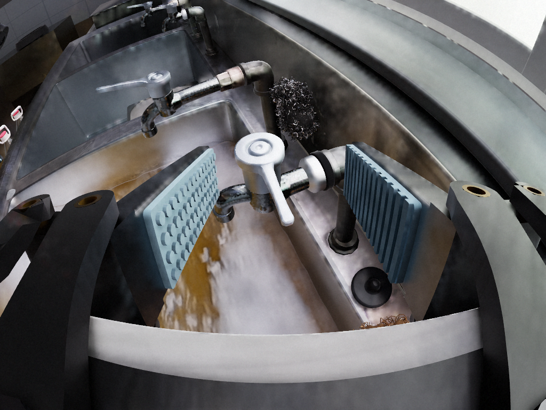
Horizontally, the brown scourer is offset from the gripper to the right.
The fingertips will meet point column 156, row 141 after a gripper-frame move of 23.8 centimetres left, 5.4 centimetres down and 37.2 centimetres forward.
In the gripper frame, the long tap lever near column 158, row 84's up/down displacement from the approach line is 4.5 centimetres up.
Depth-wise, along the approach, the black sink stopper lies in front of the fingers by 8.9 centimetres.
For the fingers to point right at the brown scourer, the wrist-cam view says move down.
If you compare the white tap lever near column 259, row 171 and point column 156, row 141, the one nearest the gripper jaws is the white tap lever near column 259, row 171.
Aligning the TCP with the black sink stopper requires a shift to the right.
